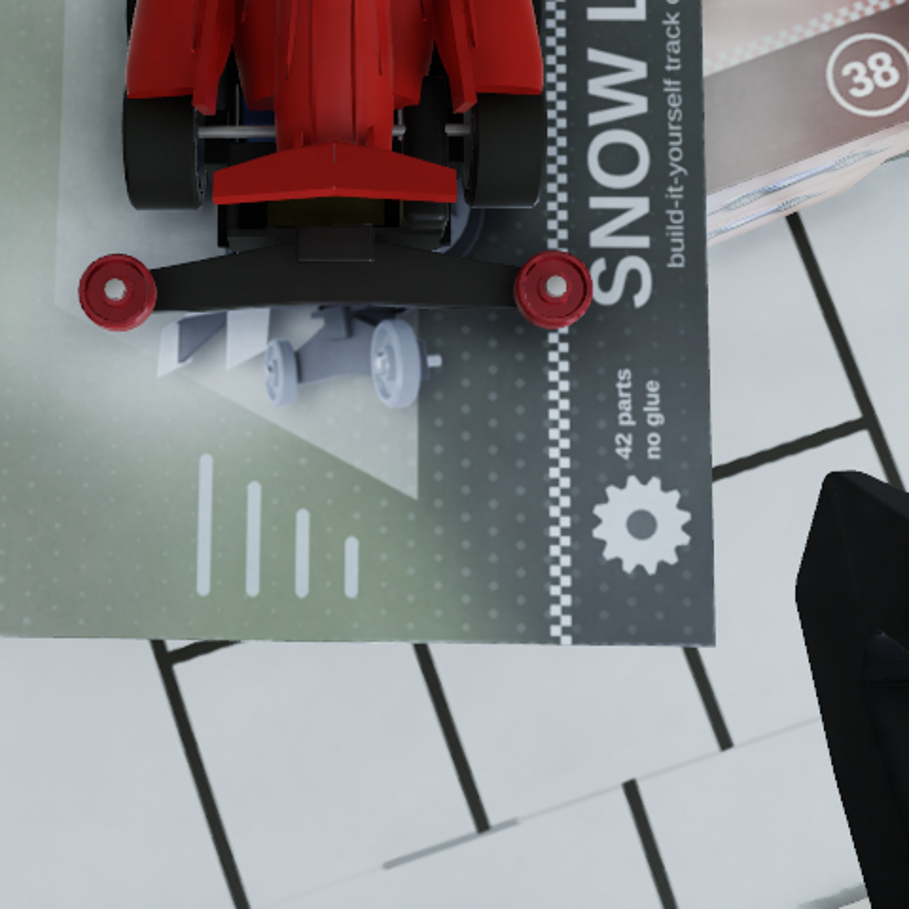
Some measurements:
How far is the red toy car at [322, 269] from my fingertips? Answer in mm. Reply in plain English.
Straight-line range from the fingertips to the red toy car at [322, 269]: 127 millimeters.
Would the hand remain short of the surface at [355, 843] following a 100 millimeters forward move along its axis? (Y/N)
Y
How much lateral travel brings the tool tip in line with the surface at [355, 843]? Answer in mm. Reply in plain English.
Lining my fingers up with the surface at [355, 843] takes a sideways move of 15 millimeters to the right.
